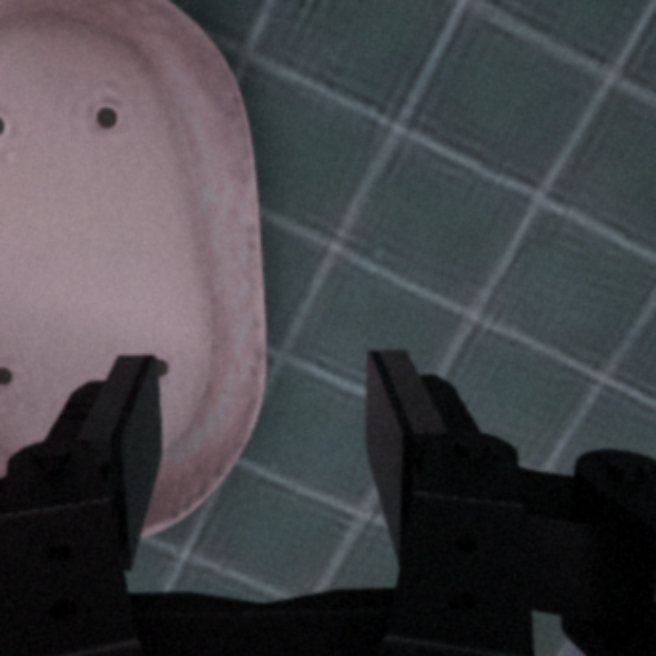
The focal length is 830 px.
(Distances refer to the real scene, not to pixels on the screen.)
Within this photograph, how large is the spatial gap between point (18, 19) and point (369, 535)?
192 millimetres

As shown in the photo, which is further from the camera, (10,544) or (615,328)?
(615,328)

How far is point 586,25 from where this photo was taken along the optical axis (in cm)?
23.3

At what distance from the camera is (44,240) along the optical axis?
237 mm

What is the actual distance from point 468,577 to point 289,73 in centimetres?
17.9

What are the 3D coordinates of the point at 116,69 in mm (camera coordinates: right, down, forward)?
(-58, -71, 223)

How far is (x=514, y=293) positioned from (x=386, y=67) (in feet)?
0.26

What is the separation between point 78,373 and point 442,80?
0.453 feet

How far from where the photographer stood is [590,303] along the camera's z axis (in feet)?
0.86

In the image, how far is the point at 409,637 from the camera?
0.07 metres

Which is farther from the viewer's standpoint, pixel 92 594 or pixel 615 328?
pixel 615 328

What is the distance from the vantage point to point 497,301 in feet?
0.85

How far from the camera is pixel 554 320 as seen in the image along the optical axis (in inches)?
10.30

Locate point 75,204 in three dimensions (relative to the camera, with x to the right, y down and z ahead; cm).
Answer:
(-7.3, -3.6, 23.4)

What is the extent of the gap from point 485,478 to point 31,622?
5.8cm

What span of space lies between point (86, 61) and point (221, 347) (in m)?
0.09

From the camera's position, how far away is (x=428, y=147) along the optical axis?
0.24 metres

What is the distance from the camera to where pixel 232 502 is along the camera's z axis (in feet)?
0.90

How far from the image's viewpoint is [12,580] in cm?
7.8

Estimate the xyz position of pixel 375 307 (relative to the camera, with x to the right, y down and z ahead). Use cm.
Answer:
(1.4, -0.7, 25.6)
